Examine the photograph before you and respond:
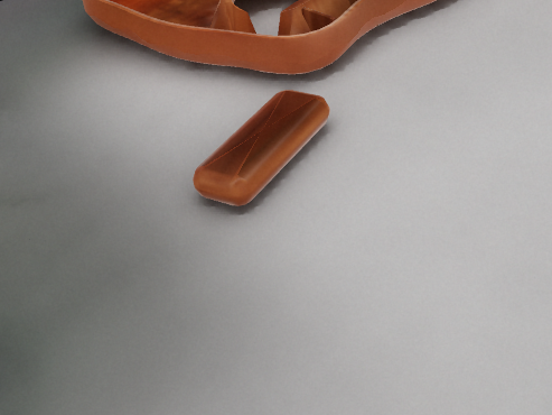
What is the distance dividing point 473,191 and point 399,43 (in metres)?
0.065

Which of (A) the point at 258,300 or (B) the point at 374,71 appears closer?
(A) the point at 258,300

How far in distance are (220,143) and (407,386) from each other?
0.083 m

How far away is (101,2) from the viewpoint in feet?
0.823

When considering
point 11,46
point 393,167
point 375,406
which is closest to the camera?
point 375,406

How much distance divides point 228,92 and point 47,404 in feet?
0.327

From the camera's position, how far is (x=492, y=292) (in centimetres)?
16.2

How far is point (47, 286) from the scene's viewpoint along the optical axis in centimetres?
17.7

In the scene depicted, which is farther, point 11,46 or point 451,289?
point 11,46

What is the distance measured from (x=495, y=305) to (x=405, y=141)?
5.3 cm

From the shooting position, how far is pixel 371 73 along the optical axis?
227mm

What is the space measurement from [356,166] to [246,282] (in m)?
0.040

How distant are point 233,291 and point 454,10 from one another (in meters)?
0.117

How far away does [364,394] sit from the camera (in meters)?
0.147

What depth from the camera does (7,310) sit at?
0.568ft

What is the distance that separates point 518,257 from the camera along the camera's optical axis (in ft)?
0.551

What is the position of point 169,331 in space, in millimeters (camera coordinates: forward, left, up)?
(163, 19, -22)

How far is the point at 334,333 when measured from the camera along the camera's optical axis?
15.8 cm

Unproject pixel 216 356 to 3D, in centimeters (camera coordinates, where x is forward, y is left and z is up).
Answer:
(15.7, 1.0, -2.5)

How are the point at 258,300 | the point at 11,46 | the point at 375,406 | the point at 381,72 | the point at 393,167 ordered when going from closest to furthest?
the point at 375,406
the point at 258,300
the point at 393,167
the point at 381,72
the point at 11,46

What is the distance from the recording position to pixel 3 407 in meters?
0.154

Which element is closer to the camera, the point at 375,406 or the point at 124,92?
the point at 375,406

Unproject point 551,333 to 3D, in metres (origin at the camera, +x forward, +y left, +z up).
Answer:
(0.153, -0.044, -0.020)
